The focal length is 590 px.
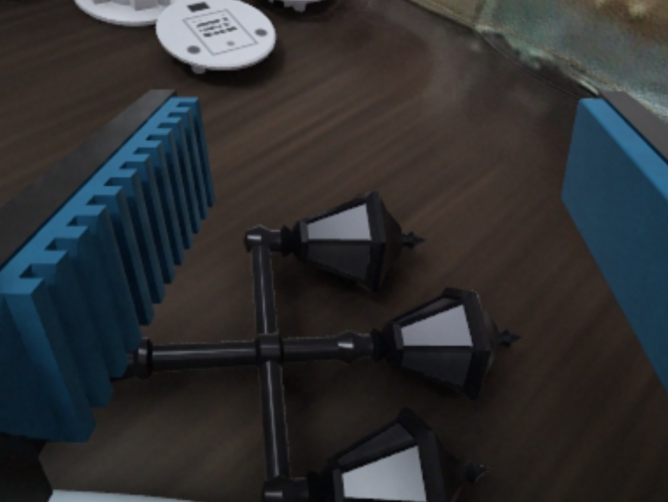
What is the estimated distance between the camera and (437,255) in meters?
0.171

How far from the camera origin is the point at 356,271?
0.147 meters

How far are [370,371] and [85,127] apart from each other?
0.111 meters

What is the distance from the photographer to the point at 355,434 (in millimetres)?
137

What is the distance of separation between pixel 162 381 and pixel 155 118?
0.259ft

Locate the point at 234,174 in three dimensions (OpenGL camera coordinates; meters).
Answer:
(-0.029, 0.023, -0.179)

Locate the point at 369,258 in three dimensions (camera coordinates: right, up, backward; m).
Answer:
(0.009, -0.002, -0.144)

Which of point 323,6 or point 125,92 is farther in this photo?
point 323,6

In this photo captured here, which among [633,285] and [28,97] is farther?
[28,97]

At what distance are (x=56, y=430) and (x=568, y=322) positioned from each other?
14.3cm

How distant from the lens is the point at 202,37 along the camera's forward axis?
0.198 m

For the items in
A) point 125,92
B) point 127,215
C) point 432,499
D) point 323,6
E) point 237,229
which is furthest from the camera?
point 323,6

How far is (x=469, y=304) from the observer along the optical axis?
13.2cm

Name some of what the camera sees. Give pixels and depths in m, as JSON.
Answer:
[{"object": "black lamp", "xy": [451, 346], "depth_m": 0.129}, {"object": "round white disc", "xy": [228, 25], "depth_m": 0.204}]

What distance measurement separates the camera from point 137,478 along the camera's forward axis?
0.126 m

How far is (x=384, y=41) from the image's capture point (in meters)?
0.230

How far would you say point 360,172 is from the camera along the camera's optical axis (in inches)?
7.34

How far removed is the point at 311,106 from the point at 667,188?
0.157 m
